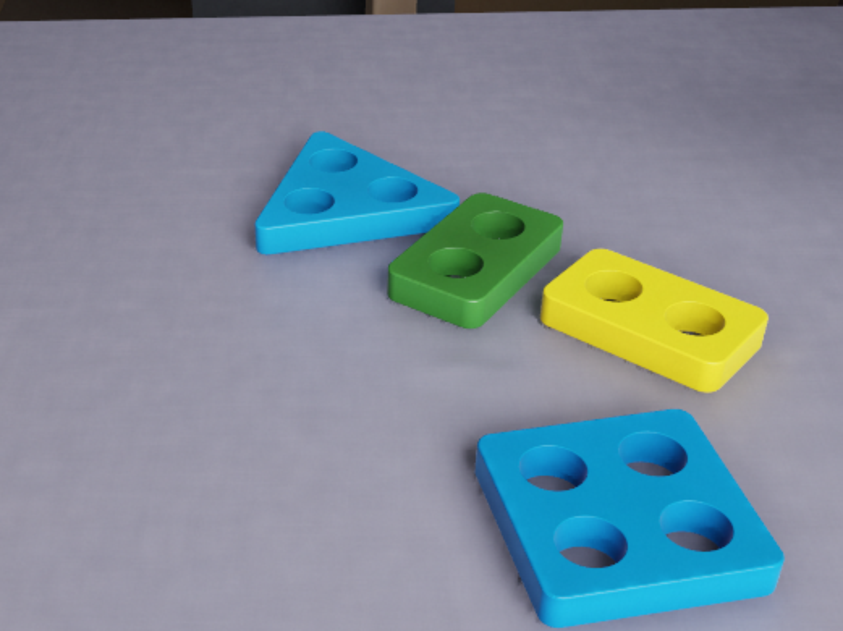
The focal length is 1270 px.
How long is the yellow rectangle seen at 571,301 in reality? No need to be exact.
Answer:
5 centimetres
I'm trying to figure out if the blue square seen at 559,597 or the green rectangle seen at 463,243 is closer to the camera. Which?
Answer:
The blue square
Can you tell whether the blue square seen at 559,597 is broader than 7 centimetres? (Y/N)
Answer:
N
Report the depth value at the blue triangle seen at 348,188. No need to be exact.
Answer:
33 centimetres
